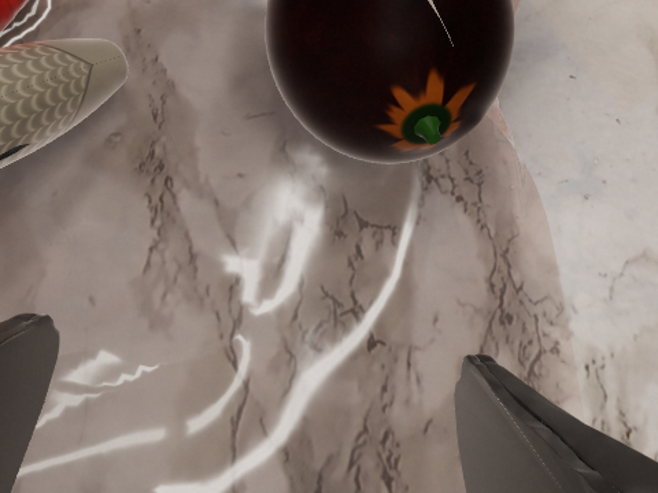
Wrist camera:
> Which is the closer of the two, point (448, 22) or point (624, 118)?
Point (448, 22).
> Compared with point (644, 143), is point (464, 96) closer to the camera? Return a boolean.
True
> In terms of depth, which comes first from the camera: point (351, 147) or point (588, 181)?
Point (351, 147).
